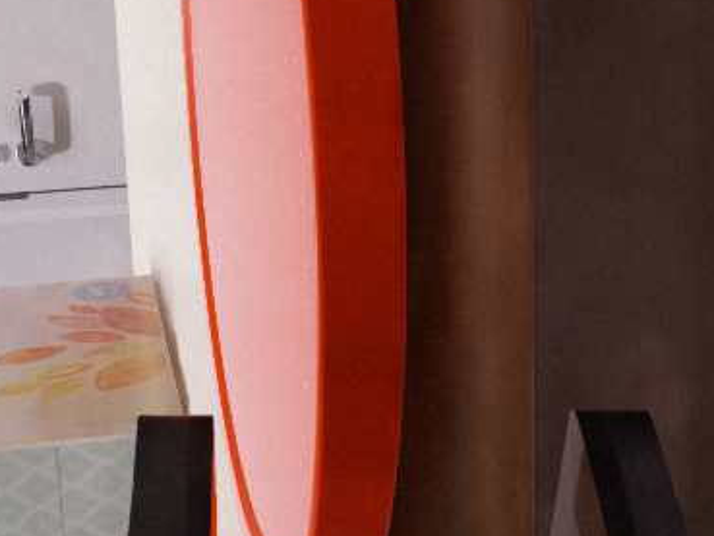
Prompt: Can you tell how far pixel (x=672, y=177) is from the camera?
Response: 18.8 cm

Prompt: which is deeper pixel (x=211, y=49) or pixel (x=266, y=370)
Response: Pixel (x=211, y=49)

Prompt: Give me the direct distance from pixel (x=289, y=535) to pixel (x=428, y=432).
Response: 2.8 cm

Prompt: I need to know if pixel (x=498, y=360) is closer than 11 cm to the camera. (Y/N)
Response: N

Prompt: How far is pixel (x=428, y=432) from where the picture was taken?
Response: 17.5 cm

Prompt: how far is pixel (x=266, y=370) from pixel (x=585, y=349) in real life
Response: 4.6 cm

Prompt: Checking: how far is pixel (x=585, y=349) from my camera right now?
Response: 19.2 cm

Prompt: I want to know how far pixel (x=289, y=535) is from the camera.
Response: 18.9 cm

